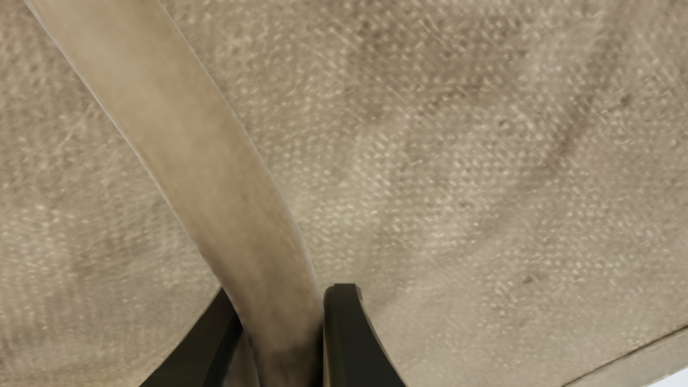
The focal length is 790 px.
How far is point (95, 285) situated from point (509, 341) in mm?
122

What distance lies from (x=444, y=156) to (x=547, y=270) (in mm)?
51

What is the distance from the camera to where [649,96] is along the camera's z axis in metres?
0.189

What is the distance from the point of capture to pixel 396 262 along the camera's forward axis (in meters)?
0.220

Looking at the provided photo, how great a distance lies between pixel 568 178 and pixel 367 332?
0.317 ft

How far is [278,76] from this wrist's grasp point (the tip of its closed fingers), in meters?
0.054

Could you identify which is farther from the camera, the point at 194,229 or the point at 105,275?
the point at 105,275

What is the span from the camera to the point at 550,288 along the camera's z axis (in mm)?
225

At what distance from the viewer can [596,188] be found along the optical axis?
0.680 ft

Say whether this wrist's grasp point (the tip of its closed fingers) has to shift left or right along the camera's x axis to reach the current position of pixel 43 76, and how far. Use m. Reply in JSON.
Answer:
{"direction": "left", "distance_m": 0.047}

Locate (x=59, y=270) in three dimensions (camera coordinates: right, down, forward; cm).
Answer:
(-7.0, 1.9, 19.4)

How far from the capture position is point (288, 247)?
0.398 feet

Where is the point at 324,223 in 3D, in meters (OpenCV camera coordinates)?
(-0.005, 0.008, 0.206)

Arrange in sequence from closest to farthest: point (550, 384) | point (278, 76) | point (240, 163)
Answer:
point (240, 163) < point (278, 76) < point (550, 384)

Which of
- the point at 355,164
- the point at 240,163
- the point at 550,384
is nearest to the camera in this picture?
the point at 240,163

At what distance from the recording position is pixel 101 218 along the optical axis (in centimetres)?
18.4

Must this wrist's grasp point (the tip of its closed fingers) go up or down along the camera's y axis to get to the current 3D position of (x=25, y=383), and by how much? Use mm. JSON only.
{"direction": "down", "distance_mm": 27}

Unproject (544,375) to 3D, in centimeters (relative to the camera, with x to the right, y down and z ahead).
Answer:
(6.2, 5.7, 24.5)

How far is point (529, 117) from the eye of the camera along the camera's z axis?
192 mm

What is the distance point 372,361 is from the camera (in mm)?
122

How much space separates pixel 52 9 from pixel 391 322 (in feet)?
0.523

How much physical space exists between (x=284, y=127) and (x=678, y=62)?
93mm

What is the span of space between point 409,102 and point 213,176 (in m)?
0.085

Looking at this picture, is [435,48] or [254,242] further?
[435,48]

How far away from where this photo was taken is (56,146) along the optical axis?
0.164m

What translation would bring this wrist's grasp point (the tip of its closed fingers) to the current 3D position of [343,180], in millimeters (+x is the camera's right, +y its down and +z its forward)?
(10, -30, 42)

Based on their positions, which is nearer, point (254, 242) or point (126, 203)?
point (254, 242)
